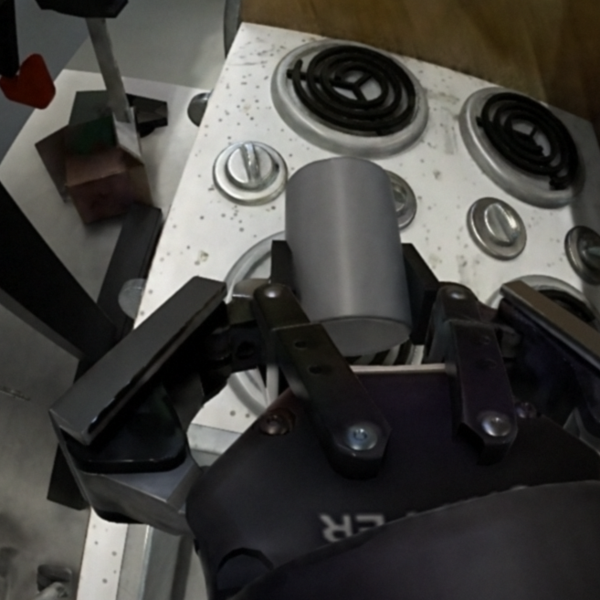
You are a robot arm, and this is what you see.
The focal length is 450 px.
- The stove knob at 242,168 — how far ahead of the fingertips along the approach axis, in cm?
- The approach depth from the fingertips to the stove knob at 242,168 is about 14.9 cm.
- Please say if the stove knob at 242,168 is on the left or right of the tool.
- With the gripper as reference, the stove knob at 242,168 sits to the left.
